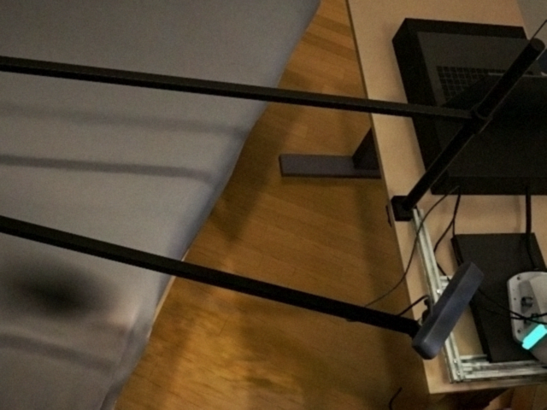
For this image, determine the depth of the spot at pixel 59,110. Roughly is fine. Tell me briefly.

About 6ft from the camera.

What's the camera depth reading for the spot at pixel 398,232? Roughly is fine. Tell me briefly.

Maybe 6ft.

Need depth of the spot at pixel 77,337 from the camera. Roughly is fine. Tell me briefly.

Its depth is about 5ft.

